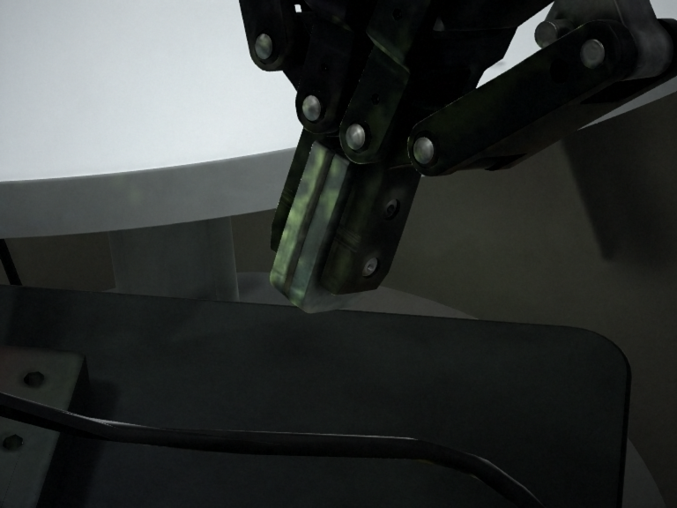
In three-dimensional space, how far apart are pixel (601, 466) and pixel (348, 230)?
Close to 7.6 inches.

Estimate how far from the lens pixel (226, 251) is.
Estimated at 57.3 inches.

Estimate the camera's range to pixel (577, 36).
It's roughly 19.8 inches from the lens.

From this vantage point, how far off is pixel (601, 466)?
The camera is 28.5 inches from pixel (601, 466).

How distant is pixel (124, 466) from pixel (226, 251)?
Around 28.6 inches.

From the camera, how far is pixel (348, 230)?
I'd estimate 21.9 inches.

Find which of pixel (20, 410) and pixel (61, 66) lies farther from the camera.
Pixel (61, 66).

